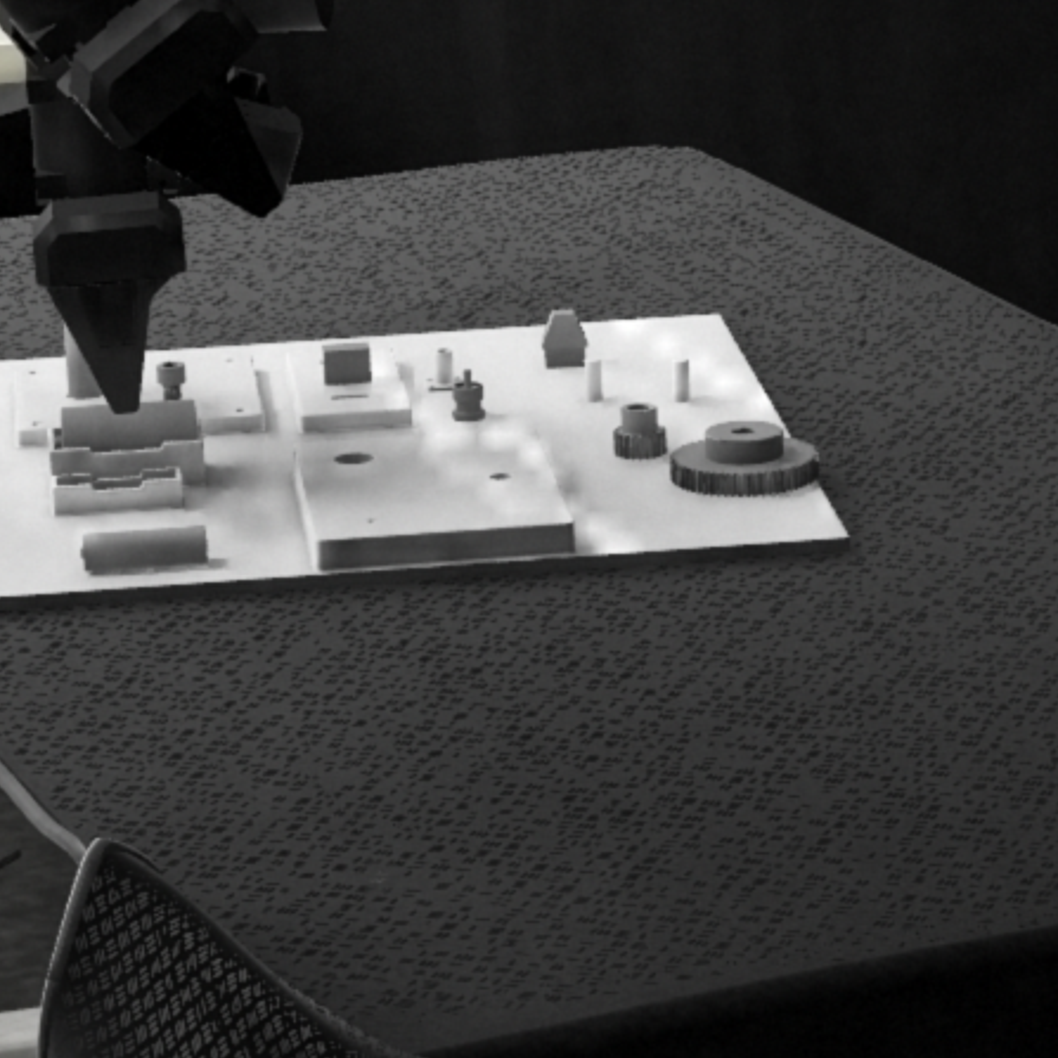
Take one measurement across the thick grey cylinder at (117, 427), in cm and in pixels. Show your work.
True size ≈ 5.7 cm
Opposite edges: (62, 431), (196, 422)
Apparent size = √((196 − 62)² + (431 − 422)²) = 134 px
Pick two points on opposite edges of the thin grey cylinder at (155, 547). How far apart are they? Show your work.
True size ≈ 5.2 cm
Opposite edges: (80, 553), (208, 544)
Apparent size = √((208 − 80)² + (553 − 544)²) = 128 px
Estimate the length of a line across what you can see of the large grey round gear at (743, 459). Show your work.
True size ≈ 6.3 cm
Opposite edges: (670, 459), (818, 459)
Apparent size = 818 − 670 = 148 px
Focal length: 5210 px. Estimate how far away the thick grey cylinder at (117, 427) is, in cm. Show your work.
Depth = focal length × true size ÷ apparent size = 5210 × 5.7 ÷ 134 = 221.6 cm
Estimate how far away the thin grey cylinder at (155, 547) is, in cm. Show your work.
Depth = focal length × true size ÷ apparent size = 5210 × 5.2 ÷ 128 = 211.7 cm
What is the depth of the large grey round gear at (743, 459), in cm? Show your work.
Depth = focal length × true size ÷ apparent size = 5210 × 6.3 ÷ 148 = 221.8 cm
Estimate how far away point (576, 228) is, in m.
2.698
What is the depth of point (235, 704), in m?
1.961
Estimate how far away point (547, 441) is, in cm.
227.7
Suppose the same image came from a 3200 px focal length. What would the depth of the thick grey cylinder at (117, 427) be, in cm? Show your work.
Depth = focal length × true size ÷ apparent size = 3200 × 5.7 ÷ 134 = 136.1 cm
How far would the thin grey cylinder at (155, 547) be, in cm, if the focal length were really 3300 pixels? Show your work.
Depth = focal length × true size ÷ apparent size = 3300 × 5.2 ÷ 128 = 134.1 cm
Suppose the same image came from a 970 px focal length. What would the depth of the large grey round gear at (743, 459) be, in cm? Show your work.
Depth = focal length × true size ÷ apparent size = 970 × 6.3 ÷ 148 = 41.3 cm
